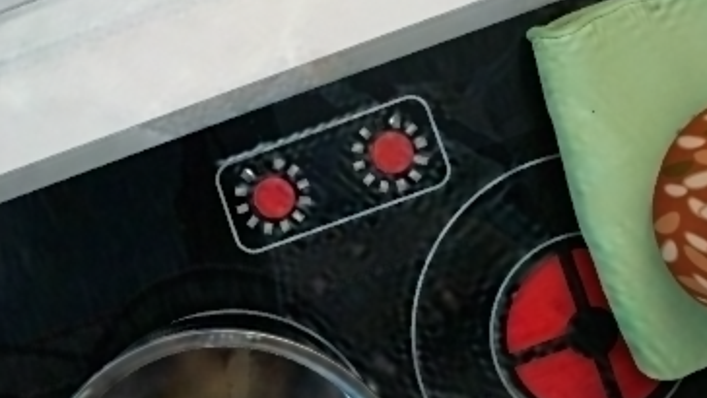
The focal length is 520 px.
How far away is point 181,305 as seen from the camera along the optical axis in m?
0.15

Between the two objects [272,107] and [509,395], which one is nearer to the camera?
[272,107]

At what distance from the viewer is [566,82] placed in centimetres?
16.2

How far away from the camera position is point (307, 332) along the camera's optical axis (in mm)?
163

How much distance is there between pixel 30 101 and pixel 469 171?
133 millimetres

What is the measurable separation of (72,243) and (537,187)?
139 millimetres

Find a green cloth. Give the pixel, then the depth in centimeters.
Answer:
[694, 32], 17.2 centimeters

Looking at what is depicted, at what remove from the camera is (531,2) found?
168mm

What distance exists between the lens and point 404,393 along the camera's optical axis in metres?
0.17

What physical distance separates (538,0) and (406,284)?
9.2 centimetres

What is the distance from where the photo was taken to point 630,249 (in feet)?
0.57

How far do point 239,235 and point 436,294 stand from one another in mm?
61

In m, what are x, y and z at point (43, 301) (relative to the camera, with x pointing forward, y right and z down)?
(0.140, -0.092, 0.031)

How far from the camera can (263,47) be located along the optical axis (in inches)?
5.99

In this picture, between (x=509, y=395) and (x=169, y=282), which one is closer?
(x=169, y=282)

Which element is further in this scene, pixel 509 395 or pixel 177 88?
pixel 509 395

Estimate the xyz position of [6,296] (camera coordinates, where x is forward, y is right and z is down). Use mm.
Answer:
(137, -102, 30)

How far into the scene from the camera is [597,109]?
0.538 ft
